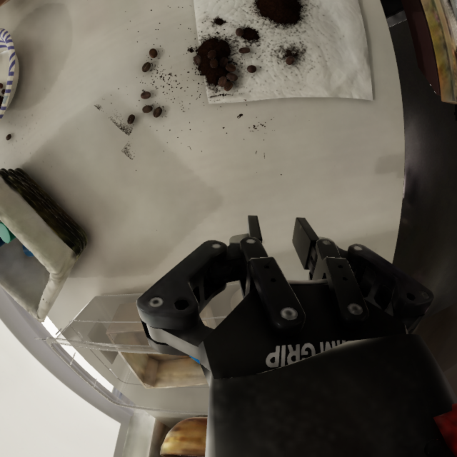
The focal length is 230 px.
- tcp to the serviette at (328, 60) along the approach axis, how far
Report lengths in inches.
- 3.1in.
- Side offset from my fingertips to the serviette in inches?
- Right by 2.5in.
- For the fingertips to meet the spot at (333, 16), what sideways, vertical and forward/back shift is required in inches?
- Right by 2.8in / up by 8.2in / forward by 3.0in.
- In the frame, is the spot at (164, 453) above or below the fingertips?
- Below.
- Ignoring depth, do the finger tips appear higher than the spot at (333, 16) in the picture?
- No.
